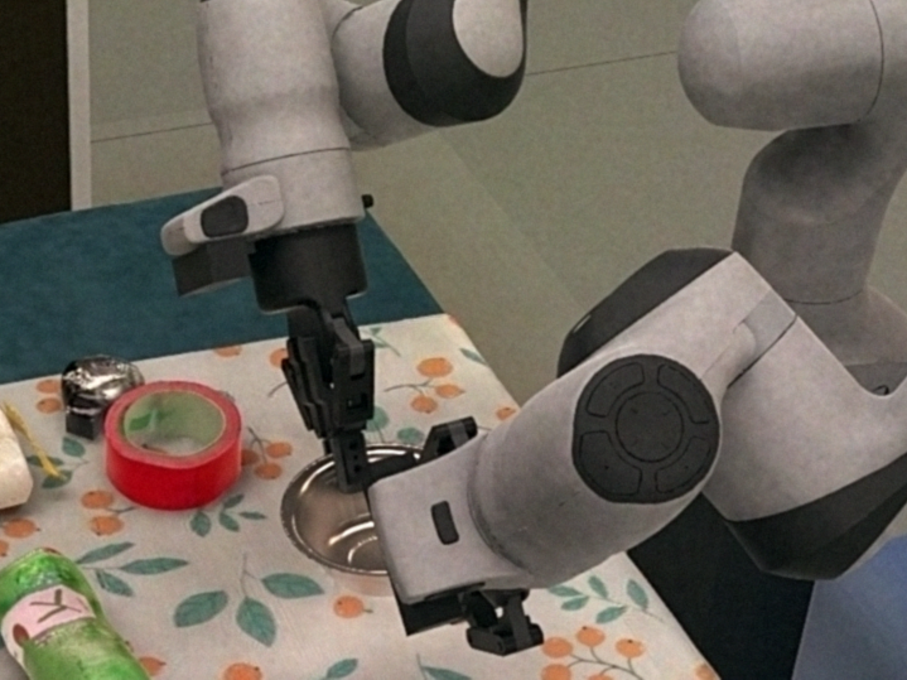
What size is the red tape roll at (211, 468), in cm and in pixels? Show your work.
Physical size: about 10.0 cm
Edge pixels: (106, 445), (240, 445)
Size in pixels = 240 - 106 = 134 px
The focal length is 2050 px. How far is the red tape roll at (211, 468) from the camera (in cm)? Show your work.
Depth = focal length * physical size / size in pixels = 2050 * 10.0 / 134 = 153.0 cm
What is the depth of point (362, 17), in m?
1.378
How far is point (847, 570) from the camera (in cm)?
101.9
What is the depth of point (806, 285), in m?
1.561
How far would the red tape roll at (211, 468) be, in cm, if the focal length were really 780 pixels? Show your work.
Depth = focal length * physical size / size in pixels = 780 * 10.0 / 134 = 58.2 cm
